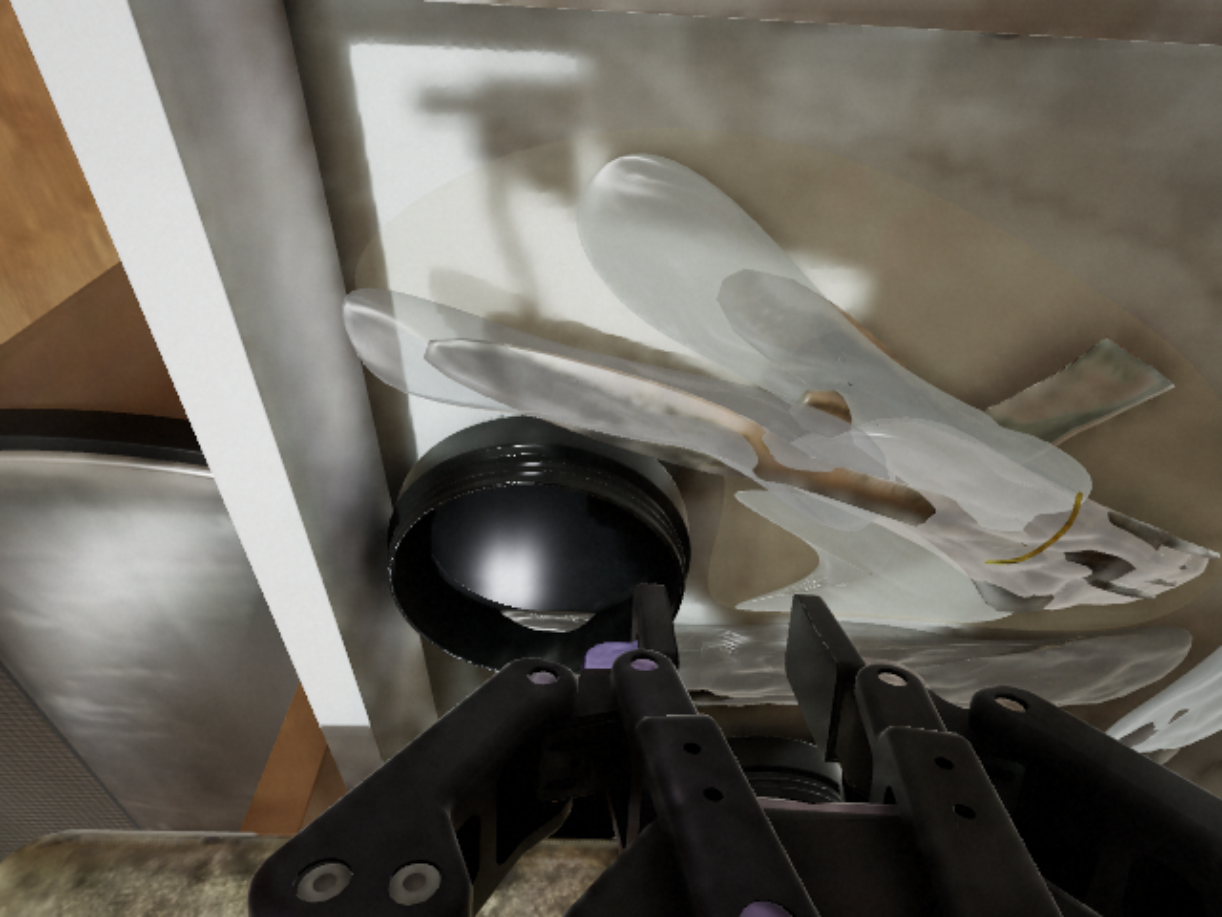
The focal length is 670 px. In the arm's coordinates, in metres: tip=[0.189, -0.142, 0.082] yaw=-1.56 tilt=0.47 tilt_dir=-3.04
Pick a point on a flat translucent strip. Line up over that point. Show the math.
Flat translucent strip: at (1102, 383)
Going straight down, the gripper lands at: (700, 478)
Offset right in the image ≈ 0.098 m
Offset up in the image ≈ 0.050 m
Image right, in the arm's axes = (cos(yaw), sin(yaw)) = (cos(-1.56), sin(-1.56)) = (0.011, -1.000)
Image up, in the arm's axes = (-sin(yaw), cos(yaw)) = (1.000, 0.011)
Move = offset right × image right + offset up × image up = 0.098 × (0.011, -1.000) + 0.050 × (1.000, 0.011) = (0.051, -0.097) m
Goal = tip + move = (0.189, -0.142) + (0.051, -0.097) = (0.240, -0.239) m
Length of the move = √(0.051² + (-0.097)²) = 0.110 m
Lined up already (within 0.02 m)? 0.110 ≥ 0.02, so no
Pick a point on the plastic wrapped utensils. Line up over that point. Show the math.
Plastic wrapped utensils: at (764, 289)
Going straight down, the gripper lands at: (700, 478)
Offset right in the image ≈ 0.007 m
Offset up in the image ≈ 0.068 m
Image right, in the arm's axes = (cos(yaw), sin(yaw)) = (cos(-1.56), sin(-1.56)) = (0.011, -1.000)
Image up, in the arm's axes = (-sin(yaw), cos(yaw)) = (1.000, 0.011)
Move = offset right × image right + offset up × image up = 0.007 × (0.011, -1.000) + 0.068 × (1.000, 0.011) = (0.068, -0.006) m
Goal = tip + move = (0.189, -0.142) + (0.068, -0.006) = (0.257, -0.148) m
Length of the move = √(0.068² + (-0.006)²) = 0.068 m
Lined up already (within 0.02 m)? 0.068 ≥ 0.02, so no
